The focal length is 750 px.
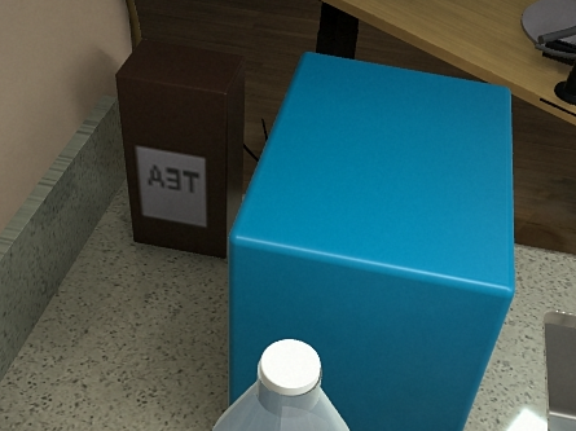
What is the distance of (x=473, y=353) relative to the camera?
1.423ft

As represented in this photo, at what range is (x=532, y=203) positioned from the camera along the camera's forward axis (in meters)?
2.21

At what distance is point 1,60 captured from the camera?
22.04 inches

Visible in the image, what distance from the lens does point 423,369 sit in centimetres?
45.1

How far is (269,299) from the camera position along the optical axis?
1.438ft

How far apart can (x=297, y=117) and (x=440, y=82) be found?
0.12 m

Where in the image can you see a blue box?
(370, 171)

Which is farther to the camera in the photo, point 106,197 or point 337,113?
point 106,197

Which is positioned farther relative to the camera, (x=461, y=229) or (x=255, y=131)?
(x=255, y=131)

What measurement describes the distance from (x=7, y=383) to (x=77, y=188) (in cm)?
18.5

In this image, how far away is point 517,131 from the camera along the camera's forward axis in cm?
249.8

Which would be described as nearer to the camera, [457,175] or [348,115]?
[457,175]

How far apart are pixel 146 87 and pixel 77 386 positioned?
0.824ft

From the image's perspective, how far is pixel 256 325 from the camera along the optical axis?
456 millimetres

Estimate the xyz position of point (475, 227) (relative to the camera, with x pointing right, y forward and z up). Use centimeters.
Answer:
(10.9, 43.4, -0.7)

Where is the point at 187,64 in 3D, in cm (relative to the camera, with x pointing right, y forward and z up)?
(-8.5, 64.1, 12.7)

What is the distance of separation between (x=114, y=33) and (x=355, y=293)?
0.46 meters

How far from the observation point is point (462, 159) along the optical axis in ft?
1.58
